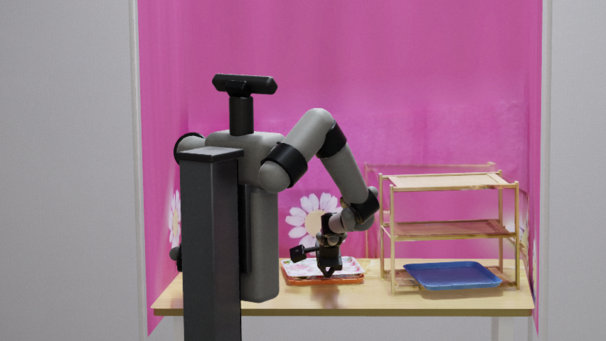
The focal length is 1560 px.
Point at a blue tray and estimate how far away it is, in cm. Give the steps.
Location: (472, 270)
Opposite edges: (413, 277), (493, 273)
Size in the image = √((493 − 413)² + (277 − 273)²) = 80 px
Physical size ≈ 23.4 cm
Depth = focal length × physical size / size in the image = 1560 × 23.4 / 80 = 456.3 cm
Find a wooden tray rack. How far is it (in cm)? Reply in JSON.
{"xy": [443, 184], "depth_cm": 436.2}
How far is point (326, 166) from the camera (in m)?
3.839
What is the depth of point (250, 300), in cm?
383.8
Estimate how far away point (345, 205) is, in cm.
393.7
